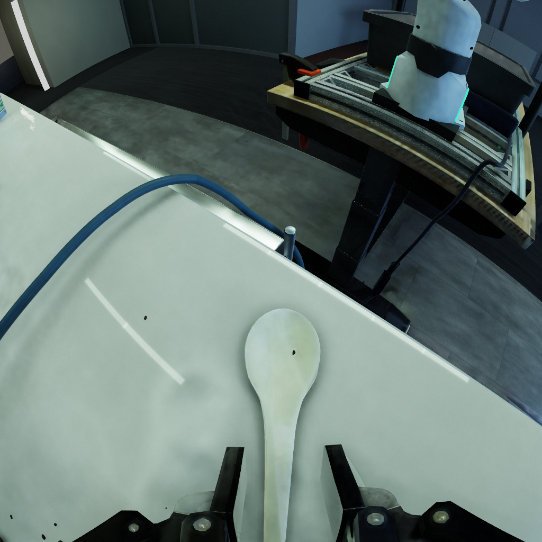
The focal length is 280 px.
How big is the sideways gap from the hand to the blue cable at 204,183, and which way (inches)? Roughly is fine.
left 2
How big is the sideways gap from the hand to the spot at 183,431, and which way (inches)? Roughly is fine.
left 2
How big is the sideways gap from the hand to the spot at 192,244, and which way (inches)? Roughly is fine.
left 2
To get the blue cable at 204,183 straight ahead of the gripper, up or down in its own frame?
up
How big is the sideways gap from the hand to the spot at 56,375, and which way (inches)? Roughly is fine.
left 6
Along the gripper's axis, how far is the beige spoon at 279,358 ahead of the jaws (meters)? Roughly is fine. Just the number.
0.05
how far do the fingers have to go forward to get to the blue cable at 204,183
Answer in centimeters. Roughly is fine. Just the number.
12
